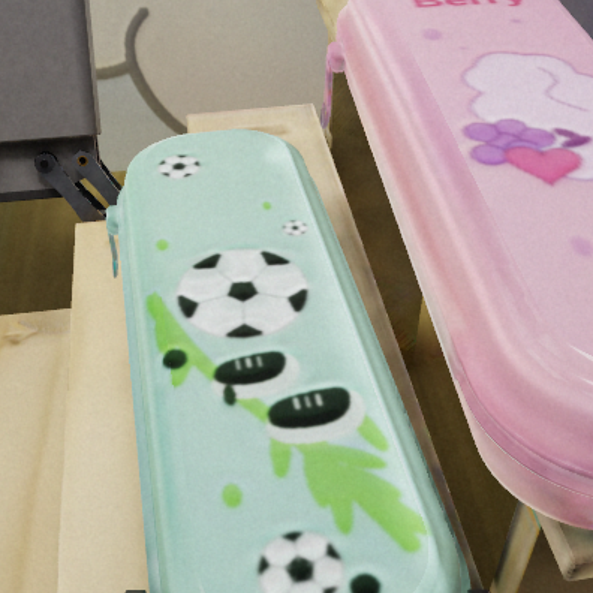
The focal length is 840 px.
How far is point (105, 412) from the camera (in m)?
0.35
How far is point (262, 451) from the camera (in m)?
0.21
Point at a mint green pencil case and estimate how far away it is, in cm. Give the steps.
Position in the image: (268, 334)
Edge pixels: (137, 453), (407, 413)
Apparent size = √((407 - 137)² + (453 - 413)²) = 273 px
True size ≈ 7.4 cm
Distance = focal length × true size / apparent size = 840 × 7.4 / 273 = 22.8 cm
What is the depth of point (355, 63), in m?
0.27
